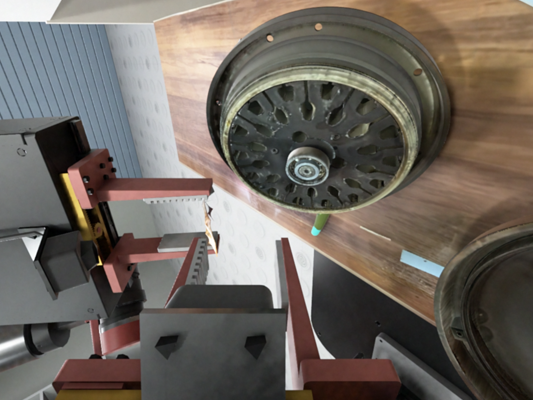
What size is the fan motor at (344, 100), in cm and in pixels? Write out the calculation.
Real size ≈ 17.8 cm
Edge pixels: (219, 155), (435, 62)
Apparent size = sqrt((435 - 219)^2 + (155 - 62)^2) = 235 px
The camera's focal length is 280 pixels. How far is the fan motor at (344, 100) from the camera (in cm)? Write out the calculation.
Distance from the camera = focal length * real size / apparent size = 280 * 17.8 / 235 = 21.2 cm
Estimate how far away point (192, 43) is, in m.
0.549
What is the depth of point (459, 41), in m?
0.217
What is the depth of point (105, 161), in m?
0.187
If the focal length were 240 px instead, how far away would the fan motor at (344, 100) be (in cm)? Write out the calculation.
Distance from the camera = focal length * real size / apparent size = 240 * 17.8 / 235 = 18.2 cm
